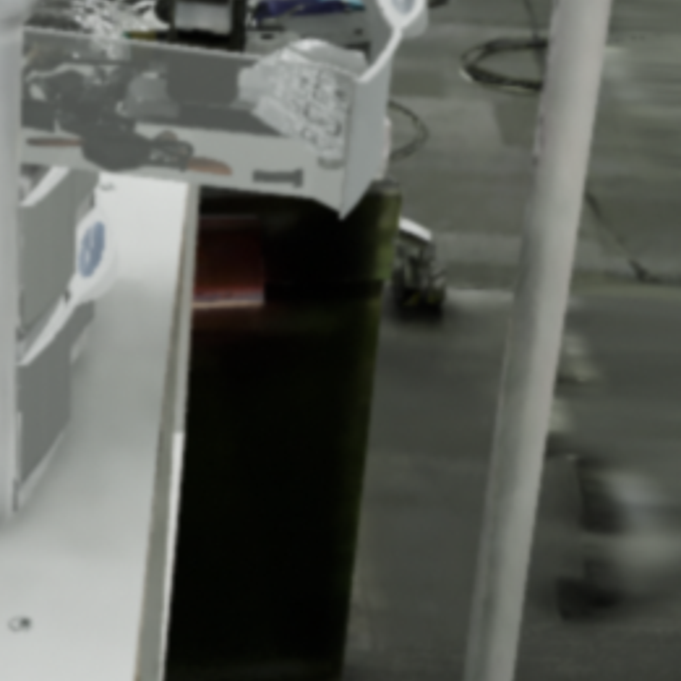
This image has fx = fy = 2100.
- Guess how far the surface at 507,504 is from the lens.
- 1.32 m
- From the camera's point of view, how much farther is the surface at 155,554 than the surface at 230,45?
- 0.34 m
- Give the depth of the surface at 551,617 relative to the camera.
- 2.08 m
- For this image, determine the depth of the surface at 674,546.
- 2.21 m
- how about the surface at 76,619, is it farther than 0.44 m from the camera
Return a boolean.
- true
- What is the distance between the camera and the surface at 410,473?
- 2.29 m
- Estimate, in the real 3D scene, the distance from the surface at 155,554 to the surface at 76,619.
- 0.34 m
